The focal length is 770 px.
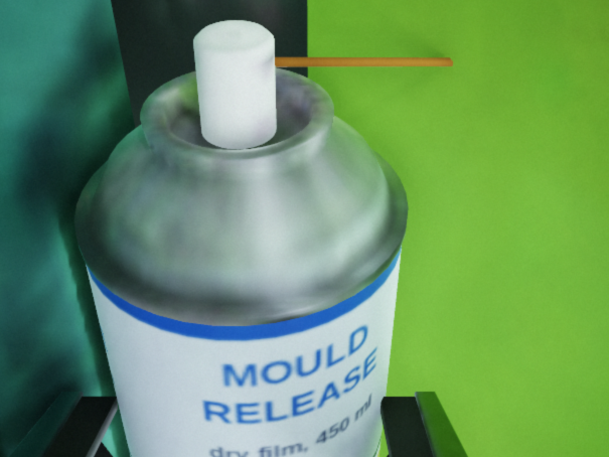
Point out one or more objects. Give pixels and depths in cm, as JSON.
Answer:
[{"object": "spray can", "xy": [207, 302], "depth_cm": 12.1}]

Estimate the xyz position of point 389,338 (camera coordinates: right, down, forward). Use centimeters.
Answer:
(1.7, 2.2, 15.2)

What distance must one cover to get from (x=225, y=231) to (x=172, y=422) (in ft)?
0.14

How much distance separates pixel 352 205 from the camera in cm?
12.7

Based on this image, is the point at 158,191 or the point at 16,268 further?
the point at 16,268

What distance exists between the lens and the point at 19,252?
144 mm

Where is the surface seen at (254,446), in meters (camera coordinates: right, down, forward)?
(-0.009, 0.040, 0.141)

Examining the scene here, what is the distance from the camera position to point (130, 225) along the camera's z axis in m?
0.12

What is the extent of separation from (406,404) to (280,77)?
0.07m

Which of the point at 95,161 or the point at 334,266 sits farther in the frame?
the point at 95,161

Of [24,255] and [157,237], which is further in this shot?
[24,255]

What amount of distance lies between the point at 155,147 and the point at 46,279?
4.6cm

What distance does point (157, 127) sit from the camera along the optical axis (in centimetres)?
12.6

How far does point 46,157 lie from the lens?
0.14 metres

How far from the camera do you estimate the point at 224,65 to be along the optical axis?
119mm

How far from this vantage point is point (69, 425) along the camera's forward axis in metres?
0.15

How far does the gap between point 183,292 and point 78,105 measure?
45 mm

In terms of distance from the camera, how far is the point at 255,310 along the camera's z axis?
0.393 feet
